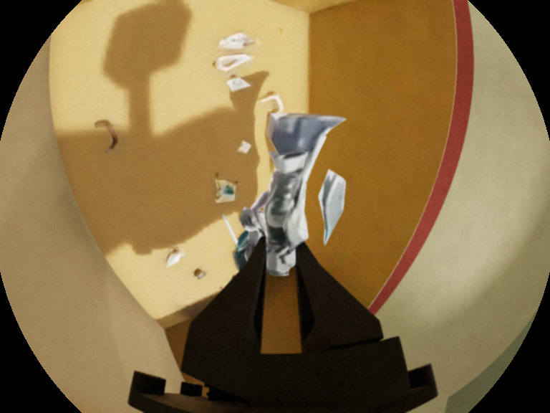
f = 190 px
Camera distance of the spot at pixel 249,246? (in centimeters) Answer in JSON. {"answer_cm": 17}
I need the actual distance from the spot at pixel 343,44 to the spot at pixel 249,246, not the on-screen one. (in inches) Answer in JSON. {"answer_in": 7}
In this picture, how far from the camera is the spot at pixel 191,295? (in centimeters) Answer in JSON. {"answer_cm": 17}
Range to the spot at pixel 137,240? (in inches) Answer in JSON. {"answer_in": 4}
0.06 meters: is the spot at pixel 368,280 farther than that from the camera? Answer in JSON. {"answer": true}
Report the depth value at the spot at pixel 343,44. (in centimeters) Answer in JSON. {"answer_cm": 10}
